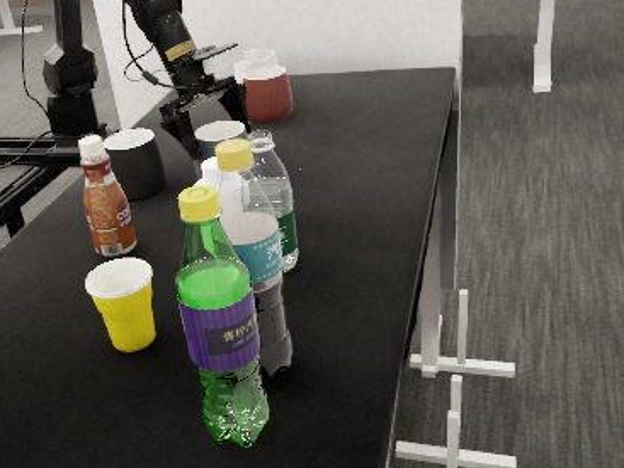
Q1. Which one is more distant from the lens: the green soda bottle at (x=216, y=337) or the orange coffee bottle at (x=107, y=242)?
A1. the orange coffee bottle

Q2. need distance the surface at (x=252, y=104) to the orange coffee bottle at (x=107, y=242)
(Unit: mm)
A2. approximately 488 millimeters

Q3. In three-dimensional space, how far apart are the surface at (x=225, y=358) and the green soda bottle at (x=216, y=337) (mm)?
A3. approximately 22 millimeters

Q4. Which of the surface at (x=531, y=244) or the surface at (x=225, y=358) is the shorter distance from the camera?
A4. the surface at (x=225, y=358)

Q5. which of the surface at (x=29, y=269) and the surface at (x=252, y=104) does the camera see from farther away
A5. the surface at (x=252, y=104)

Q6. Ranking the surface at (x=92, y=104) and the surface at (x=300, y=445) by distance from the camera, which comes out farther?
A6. the surface at (x=92, y=104)

